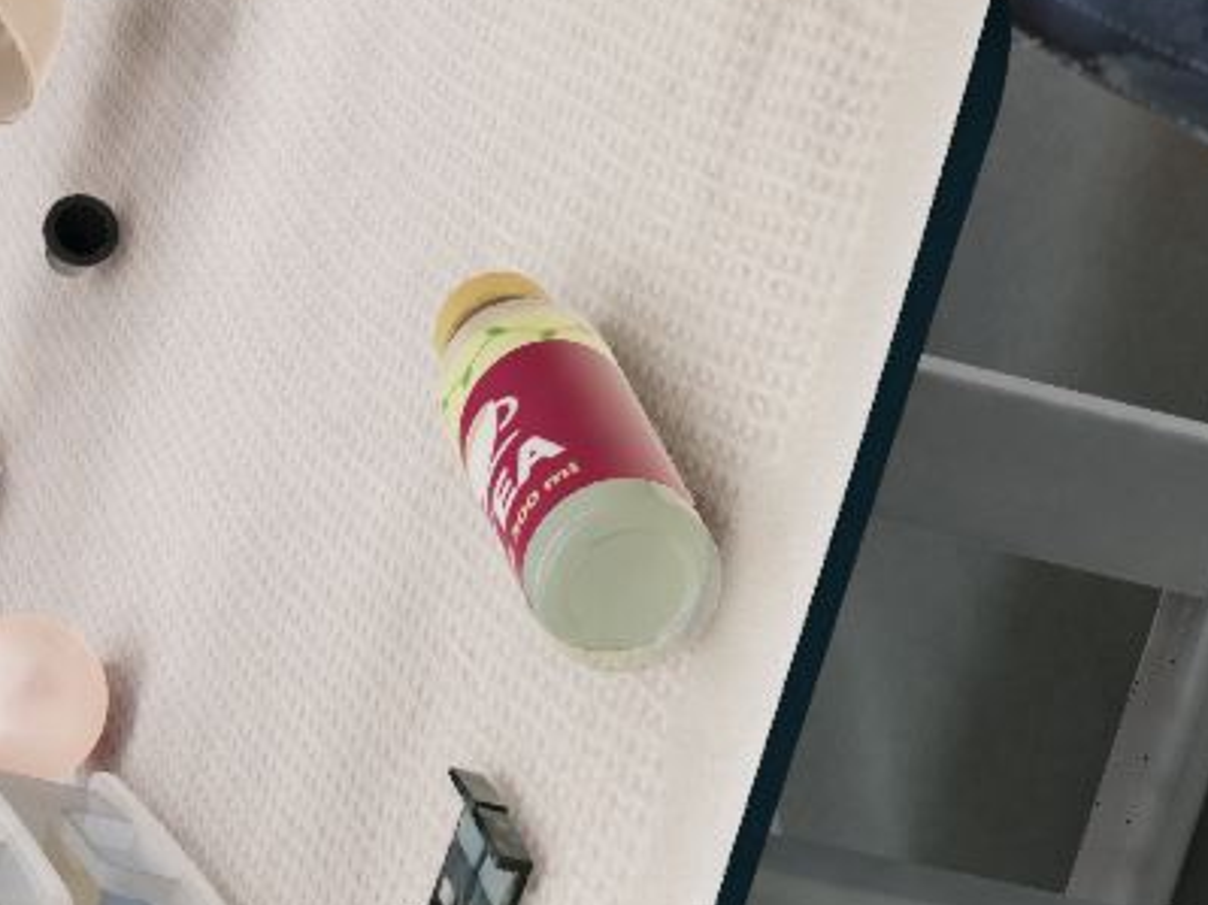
Q: distance between the bottle at <537, 404> and the pink ball at <7, 667> (m)? Roughly is fine. Number only.
Answer:
0.5
Please tell me the depth of the bottle at <537, 404> as seen from the camera. Answer in m. Roughly is fine. Number only.
Answer:
1.6
Tell me if the bottle at <537, 404> would slide into a 0.036 m opening without touching the sides.
Answer:
Nope
